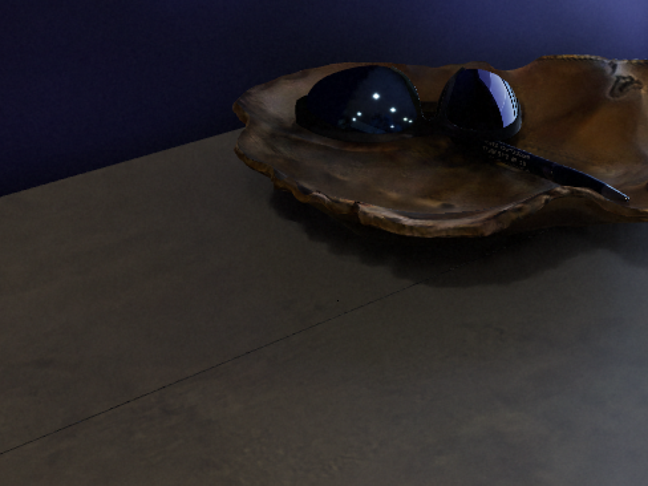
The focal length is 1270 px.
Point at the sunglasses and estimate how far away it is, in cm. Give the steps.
Pixel: (377, 92)
Endpoints: (296, 104), (518, 104)
Size in the image = 518 - 296 = 222 px
Real size ~ 13.4 cm
Distance = focal length * real size / size in the image = 1270 * 13.4 / 222 = 76.7 cm
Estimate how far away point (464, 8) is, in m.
0.985
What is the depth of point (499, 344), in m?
0.603
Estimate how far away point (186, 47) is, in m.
0.825
